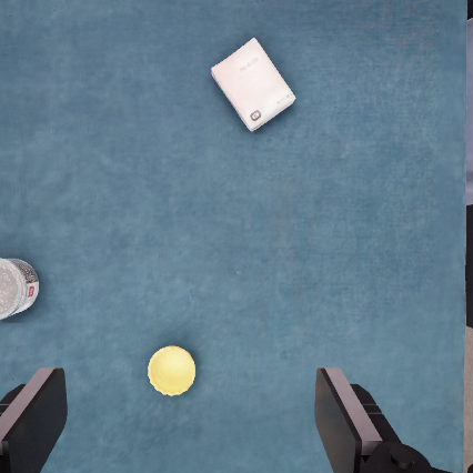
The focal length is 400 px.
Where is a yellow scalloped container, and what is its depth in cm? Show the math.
Location: (175, 375)
Endpoints: (171, 346), (171, 394)
Apparent size = 394 - 346 = 48 px
Physical size: about 4.8 cm
Depth = focal length * physical size / apparent size = 400 * 4.8 / 48 = 40.0 cm
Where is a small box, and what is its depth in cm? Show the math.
Location: (269, 96)
Endpoints: (232, 54), (274, 116)
Apparent size = sqrt((274 - 232)^2 + (116 - 54)^2) = 75 px
Physical size: about 7.4 cm
Depth = focal length * physical size / apparent size = 400 * 7.4 / 75 = 39.5 cm
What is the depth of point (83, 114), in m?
0.43
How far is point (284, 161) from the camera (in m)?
0.42
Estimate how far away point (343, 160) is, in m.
0.41
